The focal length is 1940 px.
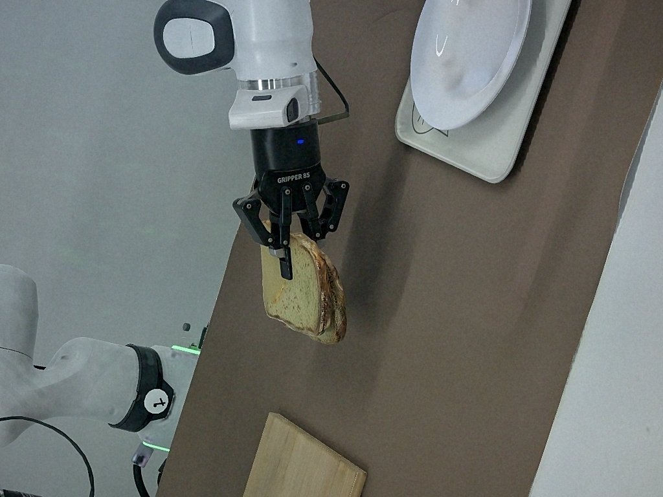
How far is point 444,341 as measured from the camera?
2.07m

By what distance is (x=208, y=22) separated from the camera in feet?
6.81

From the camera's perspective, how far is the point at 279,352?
239.4cm

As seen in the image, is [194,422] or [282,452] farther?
[194,422]

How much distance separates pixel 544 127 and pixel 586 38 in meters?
0.10

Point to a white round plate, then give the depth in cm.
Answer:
[468,45], 214.8 cm

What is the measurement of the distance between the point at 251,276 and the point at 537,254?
2.072 feet

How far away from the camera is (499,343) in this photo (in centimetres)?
198.0

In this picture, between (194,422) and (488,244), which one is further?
(194,422)

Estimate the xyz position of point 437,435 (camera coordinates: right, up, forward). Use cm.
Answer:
(11.2, -19.8, 204.3)

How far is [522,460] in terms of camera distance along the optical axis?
6.232ft

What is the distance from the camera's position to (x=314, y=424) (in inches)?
89.58

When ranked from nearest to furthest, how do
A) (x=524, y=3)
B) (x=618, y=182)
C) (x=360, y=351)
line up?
(x=618, y=182), (x=524, y=3), (x=360, y=351)

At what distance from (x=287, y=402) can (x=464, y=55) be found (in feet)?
1.61

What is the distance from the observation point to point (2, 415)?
255.2 centimetres

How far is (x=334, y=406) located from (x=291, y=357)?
140mm

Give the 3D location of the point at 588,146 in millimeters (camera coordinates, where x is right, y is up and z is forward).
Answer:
(255, 101, 1924)

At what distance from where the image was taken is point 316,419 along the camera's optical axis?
7.465 feet

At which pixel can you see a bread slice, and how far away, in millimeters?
(309,309), 2128 millimeters
